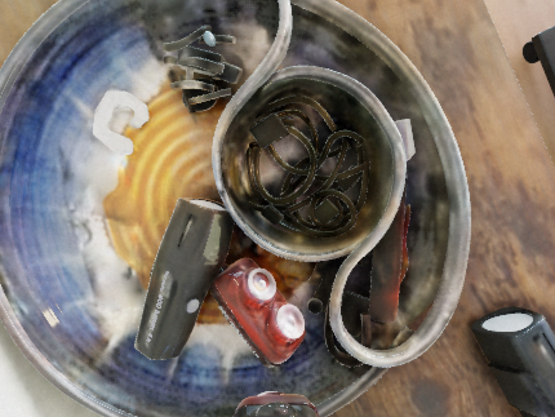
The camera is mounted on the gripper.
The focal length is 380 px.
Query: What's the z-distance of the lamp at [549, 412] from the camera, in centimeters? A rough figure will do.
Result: 23 cm
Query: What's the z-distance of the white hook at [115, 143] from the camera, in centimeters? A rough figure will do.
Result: 24 cm
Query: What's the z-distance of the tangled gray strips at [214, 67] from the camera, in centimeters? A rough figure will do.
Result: 21 cm
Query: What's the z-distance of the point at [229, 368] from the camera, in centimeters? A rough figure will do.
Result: 25 cm
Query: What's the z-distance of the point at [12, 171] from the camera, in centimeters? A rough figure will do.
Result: 23 cm
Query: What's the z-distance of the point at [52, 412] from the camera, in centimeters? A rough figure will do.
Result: 23 cm
